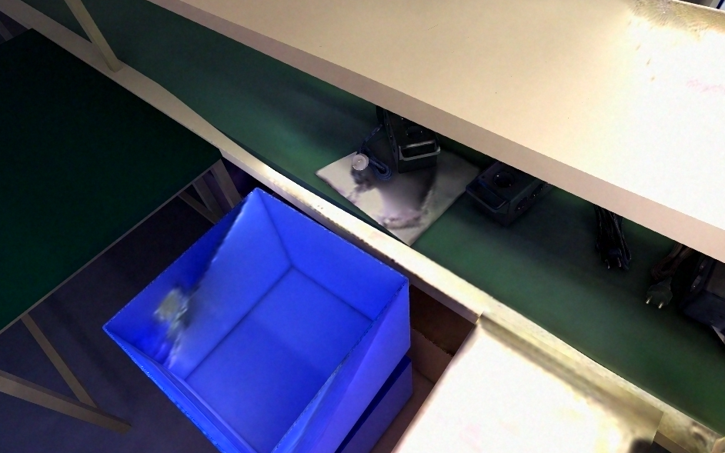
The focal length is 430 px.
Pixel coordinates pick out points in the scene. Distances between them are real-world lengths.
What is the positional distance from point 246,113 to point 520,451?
105.3 cm

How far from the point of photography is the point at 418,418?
2.347 ft

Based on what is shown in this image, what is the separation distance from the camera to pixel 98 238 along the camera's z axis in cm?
103.2

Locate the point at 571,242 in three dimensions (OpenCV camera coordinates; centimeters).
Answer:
(42.6, 3.3, 88.6)

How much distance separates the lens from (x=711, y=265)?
28.67 inches

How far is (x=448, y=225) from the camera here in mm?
942

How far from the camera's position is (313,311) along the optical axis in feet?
4.265

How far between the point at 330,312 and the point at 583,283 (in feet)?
2.328

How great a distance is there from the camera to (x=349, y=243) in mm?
965

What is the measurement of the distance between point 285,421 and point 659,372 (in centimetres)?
84.6

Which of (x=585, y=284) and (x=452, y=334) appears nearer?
(x=585, y=284)

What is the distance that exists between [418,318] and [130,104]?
3.616 ft

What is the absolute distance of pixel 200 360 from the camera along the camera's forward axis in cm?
123.7

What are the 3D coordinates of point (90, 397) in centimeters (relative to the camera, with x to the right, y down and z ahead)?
(-89.2, 56.0, 140.7)

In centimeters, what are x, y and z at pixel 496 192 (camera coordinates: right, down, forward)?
(26.5, -6.7, 86.2)

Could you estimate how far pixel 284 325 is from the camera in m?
1.282

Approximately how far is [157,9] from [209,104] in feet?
2.292

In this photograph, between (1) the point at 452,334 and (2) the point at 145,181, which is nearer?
(2) the point at 145,181

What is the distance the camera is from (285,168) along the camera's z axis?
3.591 ft

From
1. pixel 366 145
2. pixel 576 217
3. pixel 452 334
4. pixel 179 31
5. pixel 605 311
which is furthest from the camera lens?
pixel 179 31

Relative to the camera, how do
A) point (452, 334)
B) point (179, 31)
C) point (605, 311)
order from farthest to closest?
point (179, 31) > point (452, 334) > point (605, 311)

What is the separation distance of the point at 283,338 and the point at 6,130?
106.7 centimetres
